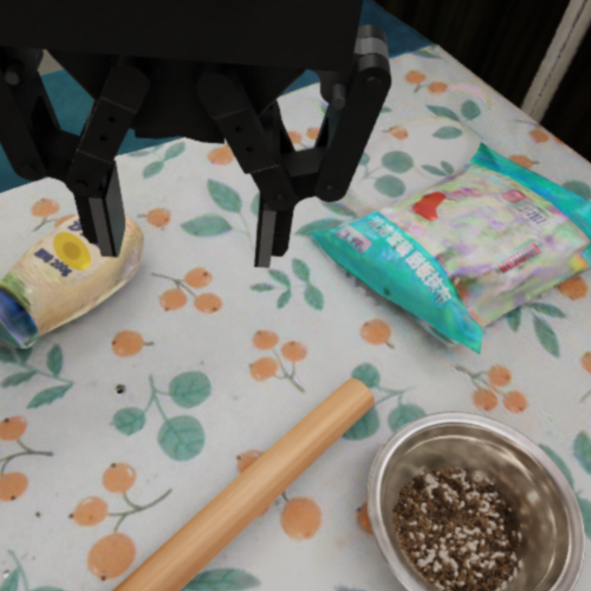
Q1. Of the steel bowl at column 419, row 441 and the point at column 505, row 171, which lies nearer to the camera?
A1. The steel bowl at column 419, row 441.

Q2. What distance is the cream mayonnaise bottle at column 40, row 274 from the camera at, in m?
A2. About 0.503 m.

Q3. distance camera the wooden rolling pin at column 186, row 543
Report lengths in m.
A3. About 0.412 m.

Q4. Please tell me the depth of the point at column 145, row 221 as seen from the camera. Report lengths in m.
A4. About 0.598 m.

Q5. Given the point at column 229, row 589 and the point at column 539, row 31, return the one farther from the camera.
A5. The point at column 539, row 31.

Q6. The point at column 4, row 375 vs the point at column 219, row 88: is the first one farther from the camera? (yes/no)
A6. Yes.

